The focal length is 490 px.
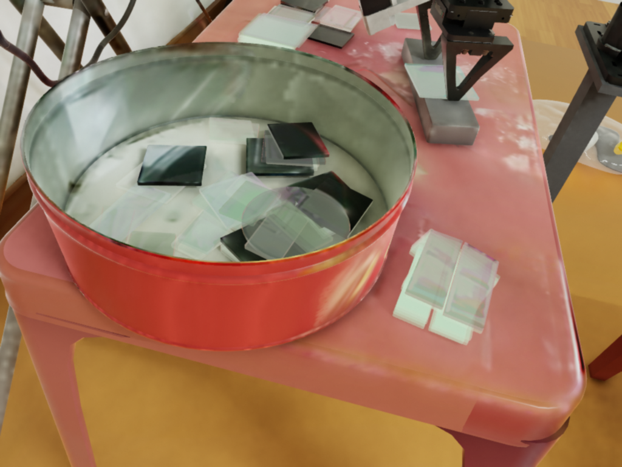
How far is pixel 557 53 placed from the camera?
211.2 centimetres

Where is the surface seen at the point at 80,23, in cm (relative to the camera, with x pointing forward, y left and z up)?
(65.8, 30.8, 28.0)

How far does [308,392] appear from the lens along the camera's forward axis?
0.909 metres

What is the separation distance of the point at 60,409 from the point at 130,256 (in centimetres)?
31.6

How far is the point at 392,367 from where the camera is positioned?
328mm

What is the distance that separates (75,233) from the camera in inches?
10.87

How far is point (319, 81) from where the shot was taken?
447 millimetres

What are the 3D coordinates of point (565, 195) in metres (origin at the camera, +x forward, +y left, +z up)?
(1.411, -0.729, 0.109)

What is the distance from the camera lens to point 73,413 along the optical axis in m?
0.489

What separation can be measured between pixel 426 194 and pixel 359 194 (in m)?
0.086

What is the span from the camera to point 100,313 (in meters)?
0.355

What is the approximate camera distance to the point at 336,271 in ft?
0.969

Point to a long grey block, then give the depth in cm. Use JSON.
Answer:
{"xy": [443, 115], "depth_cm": 51.8}

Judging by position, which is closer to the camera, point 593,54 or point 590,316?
point 593,54

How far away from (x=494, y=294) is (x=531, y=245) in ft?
0.246

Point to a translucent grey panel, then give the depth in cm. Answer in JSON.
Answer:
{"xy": [462, 294], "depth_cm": 33.8}

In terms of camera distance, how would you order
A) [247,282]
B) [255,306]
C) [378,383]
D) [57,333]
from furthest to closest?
[57,333] → [378,383] → [255,306] → [247,282]

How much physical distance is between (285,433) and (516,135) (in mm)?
610

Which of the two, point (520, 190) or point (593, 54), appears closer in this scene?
point (520, 190)
